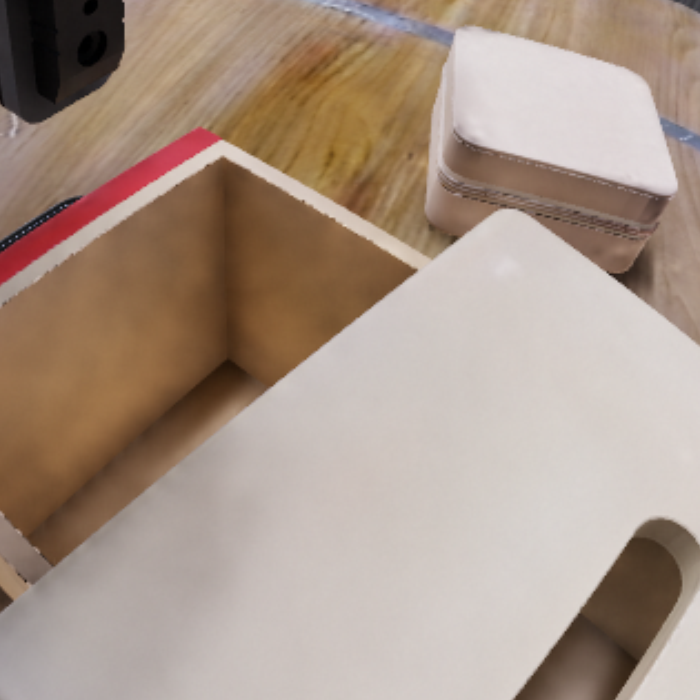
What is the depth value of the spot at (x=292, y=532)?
12.0 cm.
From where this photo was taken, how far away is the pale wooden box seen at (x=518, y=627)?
11.6 cm.
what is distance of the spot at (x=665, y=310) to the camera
32.7 cm.
